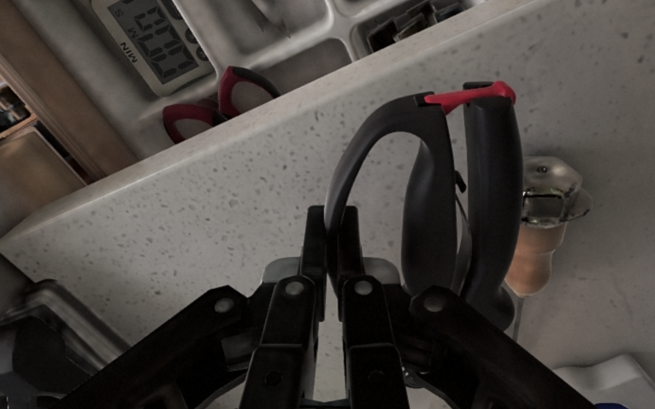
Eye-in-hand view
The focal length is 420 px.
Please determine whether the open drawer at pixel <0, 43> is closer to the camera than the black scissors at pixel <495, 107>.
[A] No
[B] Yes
[A] No
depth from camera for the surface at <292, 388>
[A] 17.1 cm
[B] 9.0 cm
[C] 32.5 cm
[B] 9.0 cm
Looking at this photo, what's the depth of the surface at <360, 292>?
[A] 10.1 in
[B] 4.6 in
[B] 4.6 in
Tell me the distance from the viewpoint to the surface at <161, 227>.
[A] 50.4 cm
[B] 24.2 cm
[B] 24.2 cm
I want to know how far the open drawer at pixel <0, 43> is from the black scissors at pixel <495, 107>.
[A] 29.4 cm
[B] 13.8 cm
[A] 29.4 cm
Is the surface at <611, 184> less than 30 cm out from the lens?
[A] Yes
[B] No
[A] Yes
